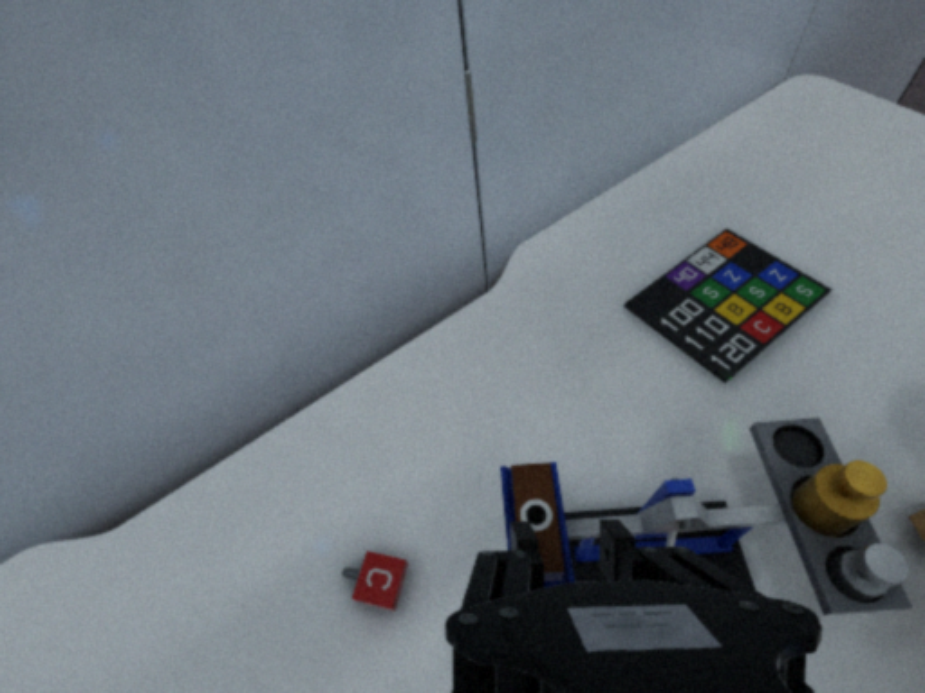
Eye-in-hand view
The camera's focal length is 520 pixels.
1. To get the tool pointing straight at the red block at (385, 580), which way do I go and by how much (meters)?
0.077 m left / 0.061 m down.
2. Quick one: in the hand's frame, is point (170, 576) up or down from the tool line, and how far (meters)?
0.070 m down.
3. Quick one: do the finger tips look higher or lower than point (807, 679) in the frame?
Higher.
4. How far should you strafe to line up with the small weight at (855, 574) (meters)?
0.122 m right.
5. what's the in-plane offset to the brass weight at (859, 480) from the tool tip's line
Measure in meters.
0.119 m right / 0.020 m up.
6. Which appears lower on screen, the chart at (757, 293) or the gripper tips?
The gripper tips.
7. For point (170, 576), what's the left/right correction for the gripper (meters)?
0.208 m left.
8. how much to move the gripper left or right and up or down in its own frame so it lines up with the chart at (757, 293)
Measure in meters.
0.189 m right / 0.105 m up.
